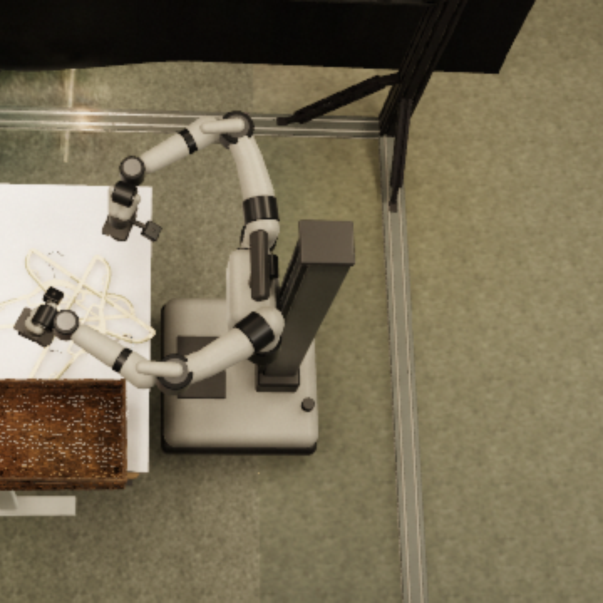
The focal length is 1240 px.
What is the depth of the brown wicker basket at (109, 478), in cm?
316.6
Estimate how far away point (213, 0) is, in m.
4.086
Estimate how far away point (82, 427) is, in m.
3.259
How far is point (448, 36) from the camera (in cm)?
372.3
